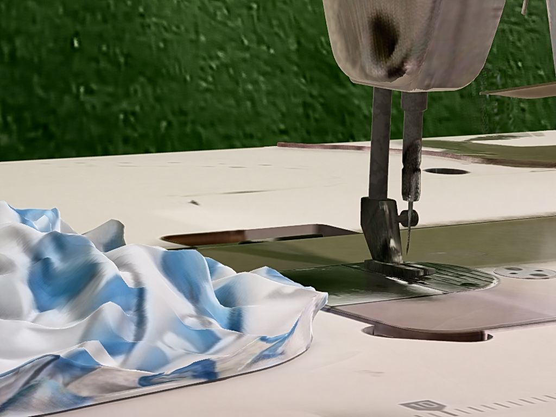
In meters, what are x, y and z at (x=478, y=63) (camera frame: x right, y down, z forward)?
(0.074, -0.054, 0.818)

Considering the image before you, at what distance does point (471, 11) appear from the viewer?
2.634 feet

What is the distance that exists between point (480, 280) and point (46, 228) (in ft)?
0.589

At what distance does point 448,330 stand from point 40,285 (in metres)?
0.140

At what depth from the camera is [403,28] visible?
796 mm

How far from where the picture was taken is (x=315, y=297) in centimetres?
70.4

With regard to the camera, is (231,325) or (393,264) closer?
(231,325)

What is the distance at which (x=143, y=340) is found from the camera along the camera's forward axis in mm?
653

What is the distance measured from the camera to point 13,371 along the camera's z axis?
59.7 cm

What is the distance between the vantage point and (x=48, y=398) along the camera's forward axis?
1.997 ft

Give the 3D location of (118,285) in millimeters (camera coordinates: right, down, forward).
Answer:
(-49, 24, 673)

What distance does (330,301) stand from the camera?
78.1cm

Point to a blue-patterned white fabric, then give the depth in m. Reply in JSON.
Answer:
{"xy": [105, 303], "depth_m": 0.659}

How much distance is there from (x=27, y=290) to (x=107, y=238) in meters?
0.089

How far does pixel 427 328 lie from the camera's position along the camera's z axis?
74.1cm

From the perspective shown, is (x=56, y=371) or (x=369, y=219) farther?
(x=369, y=219)
